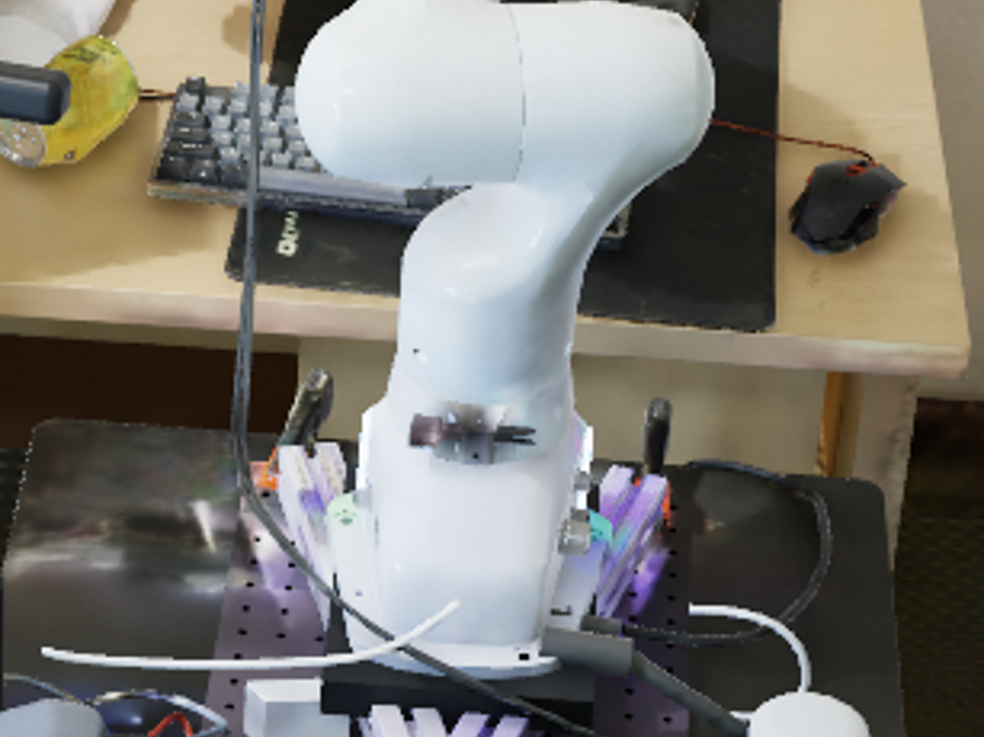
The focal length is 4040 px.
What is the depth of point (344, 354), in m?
3.17
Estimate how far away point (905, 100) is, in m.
3.23
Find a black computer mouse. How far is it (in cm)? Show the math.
Pixel: (828, 209)
Endpoints: (807, 185), (877, 225)
Size in the image = sqrt((877 - 807)^2 + (225 - 185)^2) = 81 px
True size: about 6.1 cm
Distance from the camera = focal length * true size / size in the image = 4040 * 6.1 / 81 = 304.2 cm
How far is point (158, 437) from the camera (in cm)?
282.6
